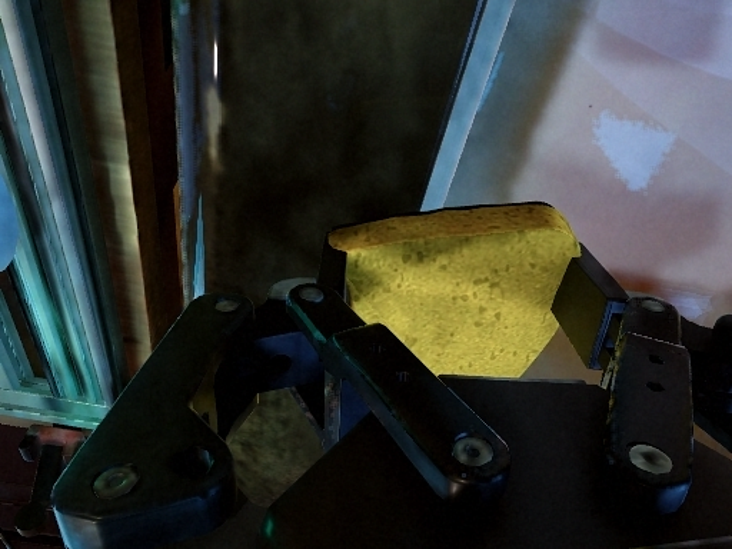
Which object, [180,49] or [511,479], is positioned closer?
[511,479]

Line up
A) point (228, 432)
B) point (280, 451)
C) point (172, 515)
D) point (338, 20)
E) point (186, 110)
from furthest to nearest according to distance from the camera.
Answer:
point (280, 451), point (186, 110), point (338, 20), point (228, 432), point (172, 515)

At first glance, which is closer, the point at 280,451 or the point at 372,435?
the point at 372,435

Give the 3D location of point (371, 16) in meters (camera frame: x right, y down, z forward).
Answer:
(0.001, -0.074, 0.154)

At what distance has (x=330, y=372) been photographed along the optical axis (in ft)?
0.341

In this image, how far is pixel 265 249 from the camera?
0.702ft

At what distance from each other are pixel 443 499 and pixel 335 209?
0.138 meters

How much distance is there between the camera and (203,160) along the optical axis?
189 mm

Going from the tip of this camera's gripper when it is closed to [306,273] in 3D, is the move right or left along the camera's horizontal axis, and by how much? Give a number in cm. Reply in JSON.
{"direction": "left", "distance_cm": 5.0}

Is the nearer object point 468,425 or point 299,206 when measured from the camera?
point 468,425

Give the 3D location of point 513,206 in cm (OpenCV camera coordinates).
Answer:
(4.3, -2.0, 15.5)

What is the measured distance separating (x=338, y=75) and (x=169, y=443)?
124mm

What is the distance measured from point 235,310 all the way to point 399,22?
0.097 metres

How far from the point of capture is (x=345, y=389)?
102mm

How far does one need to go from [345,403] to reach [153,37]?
327mm

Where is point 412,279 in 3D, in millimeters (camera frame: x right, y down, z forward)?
(14, 1, 156)

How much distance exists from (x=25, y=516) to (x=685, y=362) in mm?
482

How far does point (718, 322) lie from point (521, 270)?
0.051 metres

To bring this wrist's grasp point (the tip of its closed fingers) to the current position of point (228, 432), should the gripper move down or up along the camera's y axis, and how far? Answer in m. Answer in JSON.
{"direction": "down", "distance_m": 0.039}

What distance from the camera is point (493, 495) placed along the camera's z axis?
7.3cm

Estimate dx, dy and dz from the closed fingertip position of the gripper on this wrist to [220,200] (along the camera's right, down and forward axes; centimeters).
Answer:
(-8.0, -2.2, 2.5)

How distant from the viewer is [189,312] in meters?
0.113

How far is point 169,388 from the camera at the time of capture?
91 mm

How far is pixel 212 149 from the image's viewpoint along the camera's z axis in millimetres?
185

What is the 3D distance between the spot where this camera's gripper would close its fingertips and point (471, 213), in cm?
2.5

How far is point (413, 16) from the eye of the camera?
0.153 m

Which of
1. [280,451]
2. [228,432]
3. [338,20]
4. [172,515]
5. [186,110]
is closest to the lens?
[172,515]
